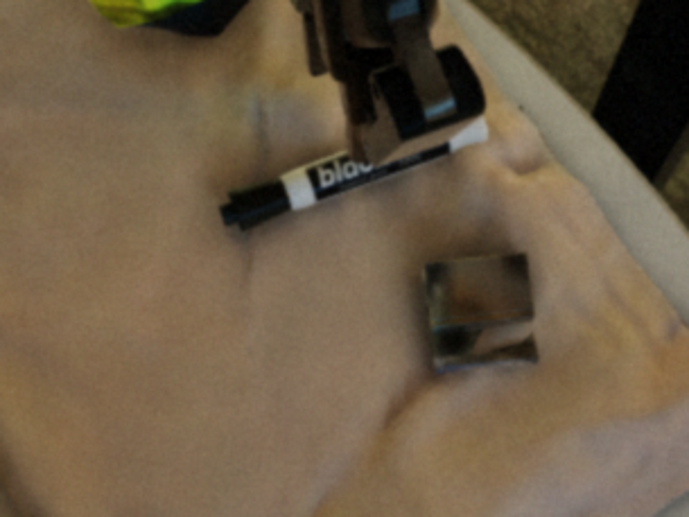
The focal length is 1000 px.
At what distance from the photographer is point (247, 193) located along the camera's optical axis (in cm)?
42.2

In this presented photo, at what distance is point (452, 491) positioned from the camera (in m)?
0.383

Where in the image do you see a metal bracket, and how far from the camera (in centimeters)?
(484, 290), 40.5 centimeters

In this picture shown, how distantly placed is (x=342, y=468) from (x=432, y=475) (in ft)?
0.118

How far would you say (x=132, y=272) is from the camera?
428 millimetres

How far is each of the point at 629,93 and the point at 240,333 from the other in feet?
1.649

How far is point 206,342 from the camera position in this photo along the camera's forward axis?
1.365ft

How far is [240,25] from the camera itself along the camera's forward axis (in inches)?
18.56

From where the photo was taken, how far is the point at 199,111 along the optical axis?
0.456m

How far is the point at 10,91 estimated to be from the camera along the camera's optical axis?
465 millimetres

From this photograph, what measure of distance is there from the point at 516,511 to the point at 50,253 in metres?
0.219

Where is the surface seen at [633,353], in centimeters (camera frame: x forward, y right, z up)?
(40.6, 11.9, -3.9)

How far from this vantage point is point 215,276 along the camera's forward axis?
42.8 centimetres

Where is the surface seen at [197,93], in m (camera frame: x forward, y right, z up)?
(0.458, -0.067, 0.076)
